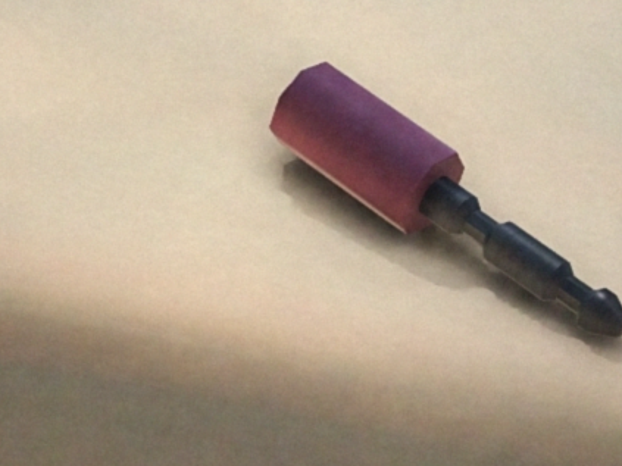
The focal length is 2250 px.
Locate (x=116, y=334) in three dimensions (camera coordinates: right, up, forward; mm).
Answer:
(-23, -12, 264)

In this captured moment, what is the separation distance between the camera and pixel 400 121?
29.7 centimetres

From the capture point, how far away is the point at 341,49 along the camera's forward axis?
34.1 cm

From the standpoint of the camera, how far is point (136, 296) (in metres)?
0.272

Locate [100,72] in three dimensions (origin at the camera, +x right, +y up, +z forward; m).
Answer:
(-0.030, 0.023, 0.319)

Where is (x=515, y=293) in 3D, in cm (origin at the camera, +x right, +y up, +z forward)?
(2.6, -0.8, 29.0)

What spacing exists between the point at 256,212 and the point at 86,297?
3.4 cm

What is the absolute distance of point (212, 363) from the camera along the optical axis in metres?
0.264

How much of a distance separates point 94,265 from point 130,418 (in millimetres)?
22

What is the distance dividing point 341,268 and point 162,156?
3.2cm

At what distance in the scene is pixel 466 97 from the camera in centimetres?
33.5

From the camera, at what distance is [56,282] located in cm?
27.1

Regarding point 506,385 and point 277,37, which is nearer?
point 506,385

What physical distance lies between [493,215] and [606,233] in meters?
0.016

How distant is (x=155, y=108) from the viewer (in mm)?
314

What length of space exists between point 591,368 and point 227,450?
4.7 centimetres

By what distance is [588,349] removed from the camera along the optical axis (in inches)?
11.09

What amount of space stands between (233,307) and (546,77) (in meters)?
0.092

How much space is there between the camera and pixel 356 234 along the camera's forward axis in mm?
295
